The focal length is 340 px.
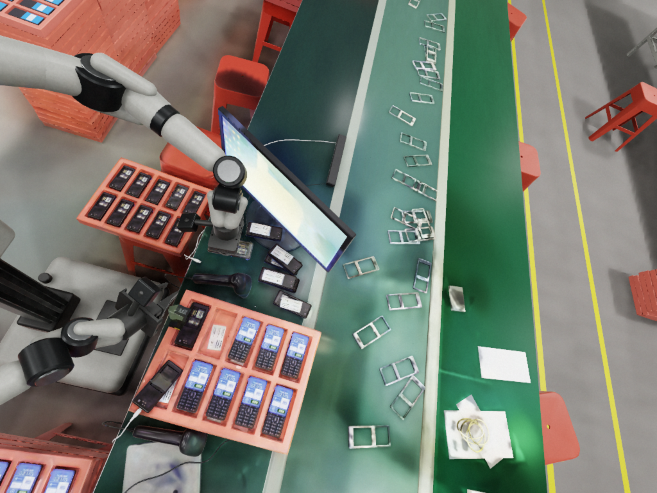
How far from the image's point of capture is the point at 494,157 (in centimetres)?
157.3

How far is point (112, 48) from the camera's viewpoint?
5.881 feet

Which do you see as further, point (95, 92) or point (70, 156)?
point (70, 156)

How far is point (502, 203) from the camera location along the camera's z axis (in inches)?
57.64

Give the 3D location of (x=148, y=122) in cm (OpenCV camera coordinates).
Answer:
(-35.3, -24.2, 66.6)

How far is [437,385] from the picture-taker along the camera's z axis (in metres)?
1.059

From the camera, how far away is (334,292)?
110.3cm

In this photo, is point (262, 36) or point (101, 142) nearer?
point (101, 142)

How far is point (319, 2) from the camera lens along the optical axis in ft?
5.611

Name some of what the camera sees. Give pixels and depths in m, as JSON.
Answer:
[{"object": "monitor", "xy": [312, 231], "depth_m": 0.938}, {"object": "red work tray", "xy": [208, 341], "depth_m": 0.883}]

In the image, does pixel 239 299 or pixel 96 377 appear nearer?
pixel 239 299

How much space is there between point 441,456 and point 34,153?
92.18 inches

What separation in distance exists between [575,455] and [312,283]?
1.336 meters

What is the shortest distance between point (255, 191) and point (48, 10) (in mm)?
1283

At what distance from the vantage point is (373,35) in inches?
67.41

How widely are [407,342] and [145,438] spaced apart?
75.7 cm

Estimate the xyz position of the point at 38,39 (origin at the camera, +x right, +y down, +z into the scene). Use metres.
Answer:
(-1.191, -0.849, 1.392)

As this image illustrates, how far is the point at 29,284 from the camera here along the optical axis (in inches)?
42.48
